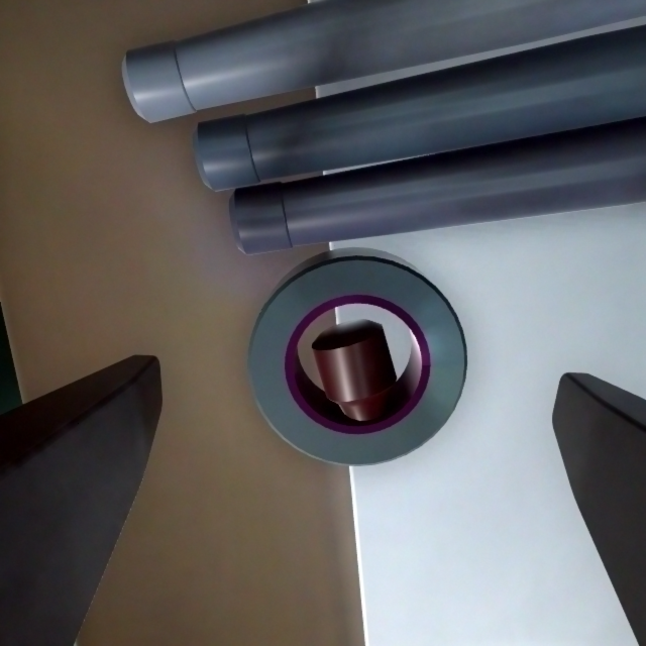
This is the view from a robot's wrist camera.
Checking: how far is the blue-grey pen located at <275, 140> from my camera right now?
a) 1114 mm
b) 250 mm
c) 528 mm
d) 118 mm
d) 118 mm
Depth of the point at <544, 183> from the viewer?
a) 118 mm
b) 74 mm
a) 118 mm
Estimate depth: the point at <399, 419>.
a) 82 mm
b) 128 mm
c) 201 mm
b) 128 mm
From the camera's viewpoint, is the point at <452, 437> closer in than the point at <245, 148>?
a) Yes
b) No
b) No
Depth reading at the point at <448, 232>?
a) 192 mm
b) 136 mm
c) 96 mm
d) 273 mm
b) 136 mm
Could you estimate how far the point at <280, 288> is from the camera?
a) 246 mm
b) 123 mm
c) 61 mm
b) 123 mm
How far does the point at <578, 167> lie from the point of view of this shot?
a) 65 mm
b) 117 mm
b) 117 mm
